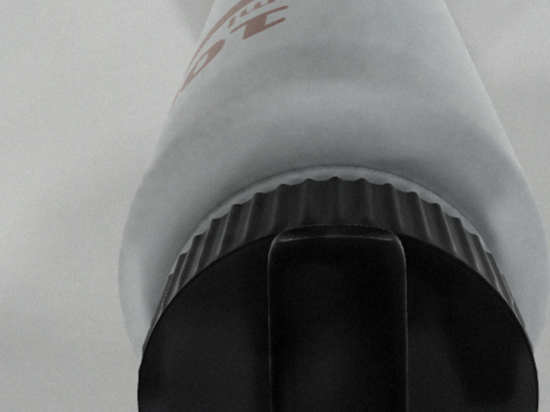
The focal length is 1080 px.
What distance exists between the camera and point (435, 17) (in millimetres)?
293

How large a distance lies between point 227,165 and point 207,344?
0.038 metres

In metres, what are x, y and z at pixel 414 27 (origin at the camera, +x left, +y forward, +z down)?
(-0.034, 0.262, -0.044)

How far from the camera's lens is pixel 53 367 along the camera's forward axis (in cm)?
46.4

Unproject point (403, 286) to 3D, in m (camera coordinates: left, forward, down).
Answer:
(-0.016, 0.135, 0.010)

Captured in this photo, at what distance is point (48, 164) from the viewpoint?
0.427 m

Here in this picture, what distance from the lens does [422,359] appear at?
7.08 inches

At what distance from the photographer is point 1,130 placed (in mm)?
422

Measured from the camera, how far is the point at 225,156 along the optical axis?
20.3 cm

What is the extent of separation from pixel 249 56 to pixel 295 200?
2.46 inches

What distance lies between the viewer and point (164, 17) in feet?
1.318

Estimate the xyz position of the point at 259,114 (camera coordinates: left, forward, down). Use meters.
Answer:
(0.003, 0.204, -0.017)

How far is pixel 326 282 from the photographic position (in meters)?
0.133

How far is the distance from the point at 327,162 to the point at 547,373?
0.290 m

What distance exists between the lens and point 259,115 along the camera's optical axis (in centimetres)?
20.4
